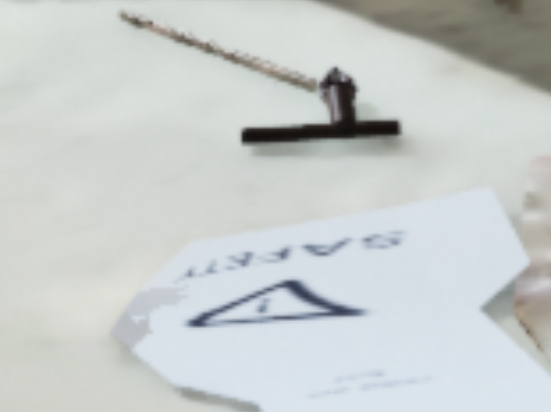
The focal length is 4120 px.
The camera sees the black chuck key located at (339, 101) at a depth of 4.7 feet.
Judging by eye, pixel (439, 339) is 4.3 feet from the camera.
The distance between the lens and pixel (360, 321) is 4.3 feet.
Pixel (439, 396) lies at roughly 4.2 feet from the camera.
